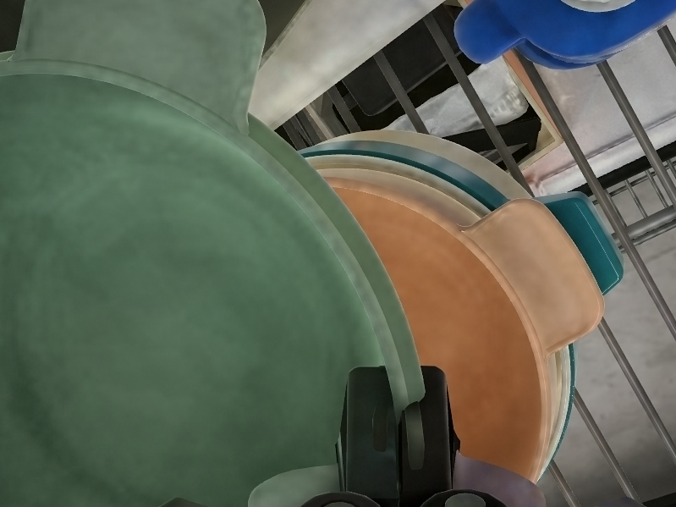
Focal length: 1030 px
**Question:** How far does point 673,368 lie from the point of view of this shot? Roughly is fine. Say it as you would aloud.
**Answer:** Forty-three inches.

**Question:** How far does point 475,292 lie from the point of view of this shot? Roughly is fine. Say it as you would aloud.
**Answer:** Twelve inches.

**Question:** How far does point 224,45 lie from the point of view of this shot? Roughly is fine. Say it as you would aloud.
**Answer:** Six inches.

